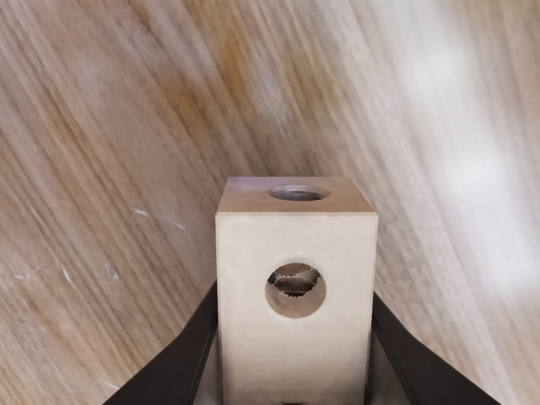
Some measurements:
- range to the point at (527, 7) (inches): 6.5
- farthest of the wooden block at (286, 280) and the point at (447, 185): point at (447, 185)
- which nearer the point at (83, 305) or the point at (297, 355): point at (297, 355)
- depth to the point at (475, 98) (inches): 7.0
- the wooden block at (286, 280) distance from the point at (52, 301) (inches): 6.8
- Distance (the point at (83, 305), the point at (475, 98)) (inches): 7.8
